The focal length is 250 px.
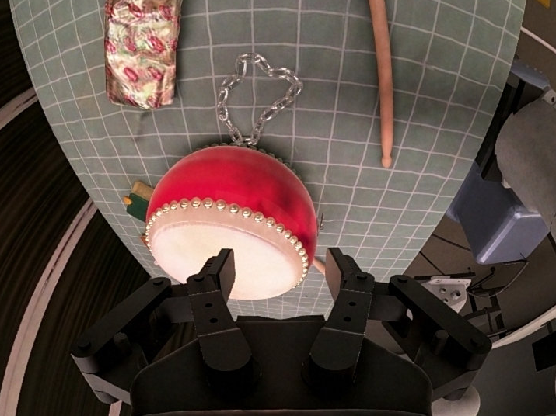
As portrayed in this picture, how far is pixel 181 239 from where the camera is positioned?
0.267 m

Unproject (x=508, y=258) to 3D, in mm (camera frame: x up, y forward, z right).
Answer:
(-125, 425, 562)

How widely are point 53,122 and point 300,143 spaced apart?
43.2cm

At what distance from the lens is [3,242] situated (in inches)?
14.84

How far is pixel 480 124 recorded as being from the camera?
0.252 meters

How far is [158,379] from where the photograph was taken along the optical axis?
51 millimetres

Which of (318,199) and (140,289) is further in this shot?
(318,199)

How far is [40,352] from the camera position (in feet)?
1.441

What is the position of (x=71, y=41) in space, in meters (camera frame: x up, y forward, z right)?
(0.226, 0.205, -0.279)

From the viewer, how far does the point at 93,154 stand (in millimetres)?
354

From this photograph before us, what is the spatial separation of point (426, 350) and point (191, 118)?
32.9 centimetres

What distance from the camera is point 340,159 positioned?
32.8 cm

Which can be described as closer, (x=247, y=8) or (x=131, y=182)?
(x=247, y=8)

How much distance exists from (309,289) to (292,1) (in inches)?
24.03

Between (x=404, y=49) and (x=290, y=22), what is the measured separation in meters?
0.125

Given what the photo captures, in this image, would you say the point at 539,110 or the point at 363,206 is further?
the point at 363,206

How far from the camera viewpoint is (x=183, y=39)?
8.79 inches
